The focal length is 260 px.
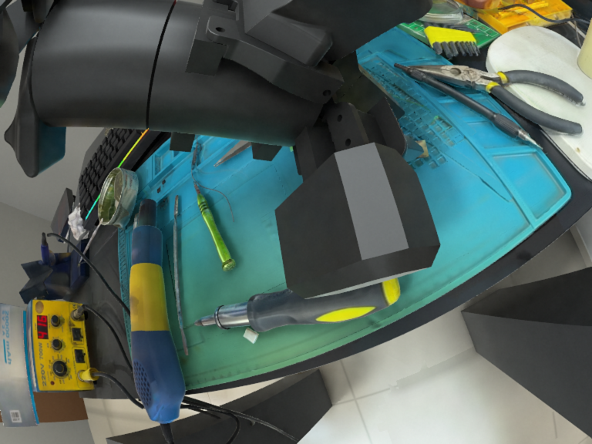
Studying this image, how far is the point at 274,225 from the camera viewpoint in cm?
20.8

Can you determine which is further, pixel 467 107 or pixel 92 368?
pixel 92 368

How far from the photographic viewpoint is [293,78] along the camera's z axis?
2.97 inches

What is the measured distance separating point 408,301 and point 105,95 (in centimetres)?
18.4

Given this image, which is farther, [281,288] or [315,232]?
[281,288]

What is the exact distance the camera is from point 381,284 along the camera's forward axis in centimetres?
13.2

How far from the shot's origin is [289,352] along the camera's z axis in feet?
0.56

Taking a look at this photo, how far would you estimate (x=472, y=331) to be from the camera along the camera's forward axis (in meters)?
0.56

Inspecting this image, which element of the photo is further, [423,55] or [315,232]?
[423,55]

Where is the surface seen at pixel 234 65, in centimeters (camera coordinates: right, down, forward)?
(-2.0, -5.2, 7.5)

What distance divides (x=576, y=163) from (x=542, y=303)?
228 mm

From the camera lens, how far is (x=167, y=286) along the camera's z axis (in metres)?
0.24

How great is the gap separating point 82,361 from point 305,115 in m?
0.44

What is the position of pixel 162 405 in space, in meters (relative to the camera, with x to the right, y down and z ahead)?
(-0.113, 0.155, 0.161)

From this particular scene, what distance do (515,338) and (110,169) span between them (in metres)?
0.67

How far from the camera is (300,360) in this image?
165mm

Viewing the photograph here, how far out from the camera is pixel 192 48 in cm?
6.1
